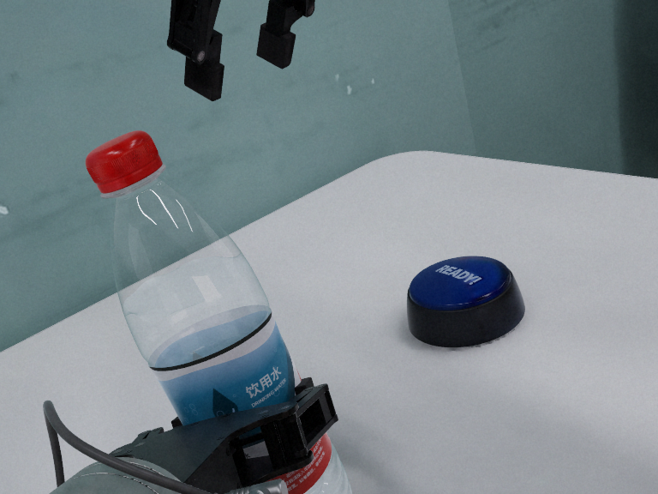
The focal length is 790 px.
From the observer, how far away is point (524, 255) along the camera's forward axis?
672 mm

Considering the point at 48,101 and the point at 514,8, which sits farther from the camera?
the point at 514,8

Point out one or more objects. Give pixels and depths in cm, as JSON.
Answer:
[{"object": "clear water bottle", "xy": [192, 297], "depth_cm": 35.2}]

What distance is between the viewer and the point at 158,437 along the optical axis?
35.5cm

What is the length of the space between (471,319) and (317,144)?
1.419 ft

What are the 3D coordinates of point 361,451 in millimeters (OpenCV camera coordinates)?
(20, 127, 493)

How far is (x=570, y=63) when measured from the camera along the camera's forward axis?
3.925ft

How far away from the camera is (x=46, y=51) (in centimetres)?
73.3

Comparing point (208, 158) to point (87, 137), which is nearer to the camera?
point (87, 137)

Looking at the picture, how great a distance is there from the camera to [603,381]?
497 millimetres

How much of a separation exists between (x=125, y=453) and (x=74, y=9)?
52.9 cm

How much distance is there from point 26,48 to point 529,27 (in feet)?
2.31

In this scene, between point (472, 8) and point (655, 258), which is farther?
point (472, 8)

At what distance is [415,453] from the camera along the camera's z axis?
0.48 metres

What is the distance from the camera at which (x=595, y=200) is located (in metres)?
0.73

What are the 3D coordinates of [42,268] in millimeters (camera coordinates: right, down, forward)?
(-278, 20, 766)

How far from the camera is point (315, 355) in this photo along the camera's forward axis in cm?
60.8

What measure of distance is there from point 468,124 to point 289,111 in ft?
0.97
